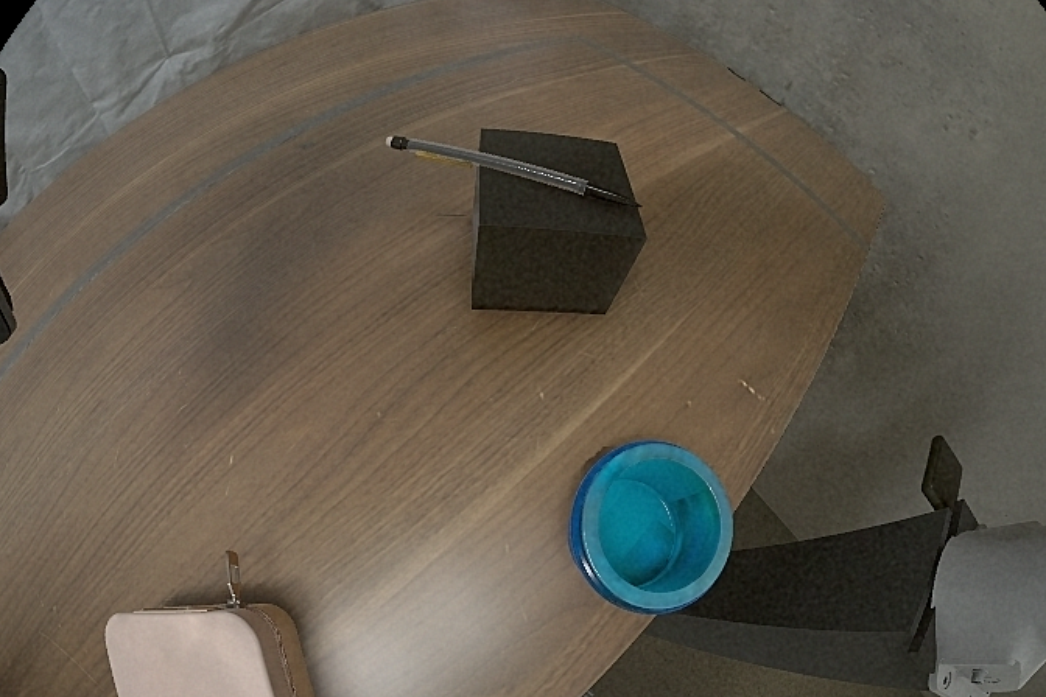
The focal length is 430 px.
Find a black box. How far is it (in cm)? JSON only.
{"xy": [573, 246], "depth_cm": 21.7}
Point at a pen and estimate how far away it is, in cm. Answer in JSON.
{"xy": [501, 165], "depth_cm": 21.3}
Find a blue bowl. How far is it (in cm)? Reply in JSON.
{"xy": [642, 512], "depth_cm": 22.8}
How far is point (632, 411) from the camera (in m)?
0.26
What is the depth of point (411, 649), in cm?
18.3
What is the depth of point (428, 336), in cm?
25.4
